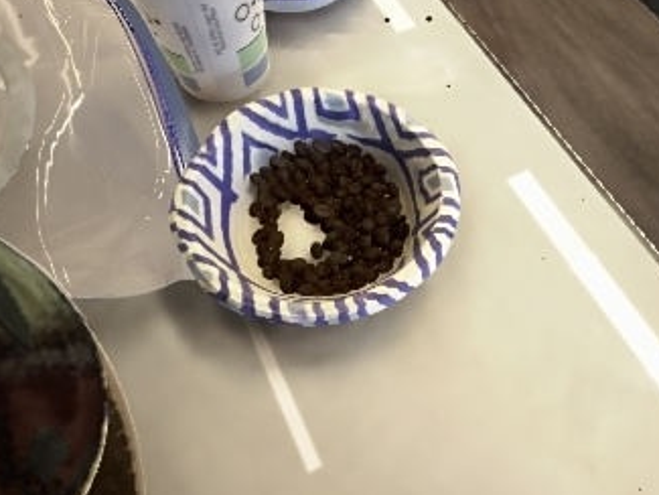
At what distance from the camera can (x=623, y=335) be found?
297mm

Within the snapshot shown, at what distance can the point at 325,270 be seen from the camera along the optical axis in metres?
0.325

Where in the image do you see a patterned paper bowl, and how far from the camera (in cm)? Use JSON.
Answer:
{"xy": [201, 216], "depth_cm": 33.1}

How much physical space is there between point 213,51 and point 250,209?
0.097 metres

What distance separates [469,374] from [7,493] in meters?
0.200

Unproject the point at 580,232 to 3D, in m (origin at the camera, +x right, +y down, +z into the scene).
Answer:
(0.153, -0.009, 0.331)

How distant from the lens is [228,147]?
34.9cm

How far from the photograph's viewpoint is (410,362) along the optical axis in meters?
0.306

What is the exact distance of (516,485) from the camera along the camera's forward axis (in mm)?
270

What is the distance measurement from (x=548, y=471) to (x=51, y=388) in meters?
0.211

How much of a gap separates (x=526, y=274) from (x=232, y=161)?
18.1cm

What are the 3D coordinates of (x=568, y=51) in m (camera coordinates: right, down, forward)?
(0.693, -0.562, 1.566)

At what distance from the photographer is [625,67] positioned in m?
1.516

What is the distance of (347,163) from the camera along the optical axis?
36.1cm

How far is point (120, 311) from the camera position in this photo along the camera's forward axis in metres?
0.341
